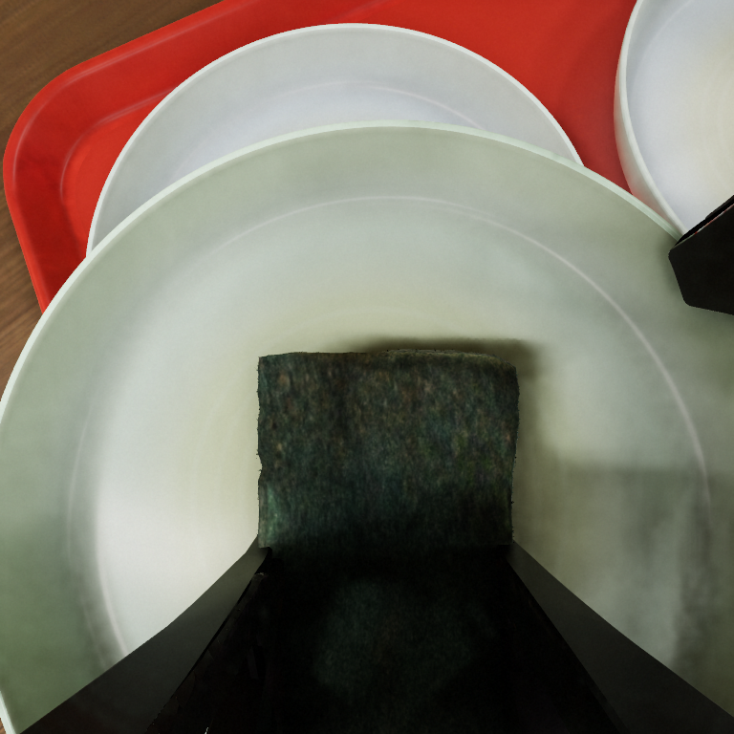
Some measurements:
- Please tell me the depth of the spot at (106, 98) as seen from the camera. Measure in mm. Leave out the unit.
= 175
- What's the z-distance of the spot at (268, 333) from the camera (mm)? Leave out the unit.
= 115
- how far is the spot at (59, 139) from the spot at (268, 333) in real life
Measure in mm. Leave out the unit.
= 149
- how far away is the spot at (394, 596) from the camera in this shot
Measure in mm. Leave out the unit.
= 80
